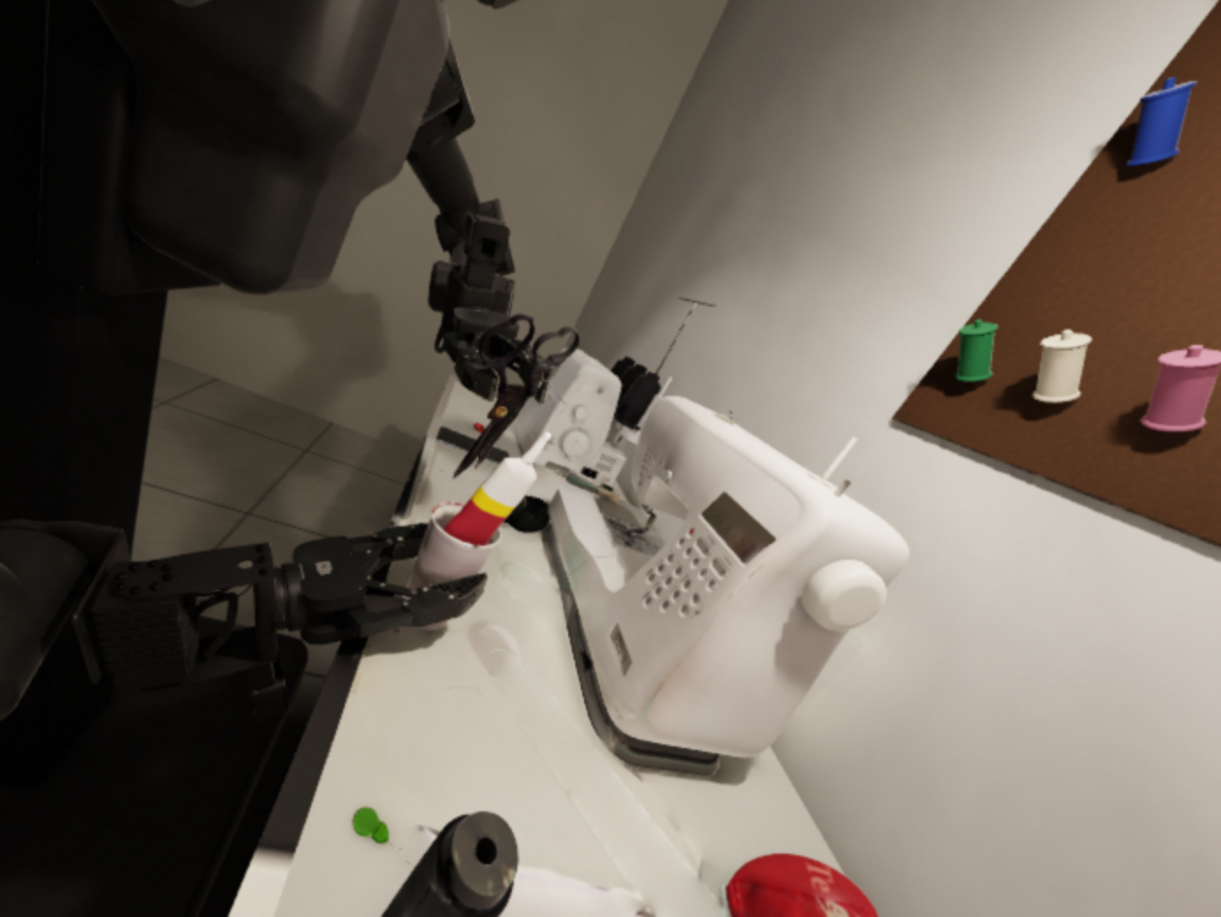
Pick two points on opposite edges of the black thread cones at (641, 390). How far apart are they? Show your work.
Physical size ≈ 13.1 cm
Endpoints: (624, 425), (652, 371)
Size in the image = √((652 − 624)² + (425 − 371)²) = 61 px
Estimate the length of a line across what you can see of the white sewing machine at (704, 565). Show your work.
Physical size ≈ 32.3 cm
Endpoints: (587, 711), (791, 459)
Size in the image = √((791 − 587)² + (711 − 459)²) = 324 px
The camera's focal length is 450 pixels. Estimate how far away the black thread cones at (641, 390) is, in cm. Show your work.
Distance from the camera = focal length × physical size / size in the image = 450 × 13.1 / 61 = 96.6 cm
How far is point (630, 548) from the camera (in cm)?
66.2
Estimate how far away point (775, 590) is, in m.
0.379
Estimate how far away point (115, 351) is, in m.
0.459
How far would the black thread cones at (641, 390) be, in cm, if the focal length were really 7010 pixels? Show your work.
Distance from the camera = focal length × physical size / size in the image = 7010 × 13.1 / 61 = 1505.4 cm
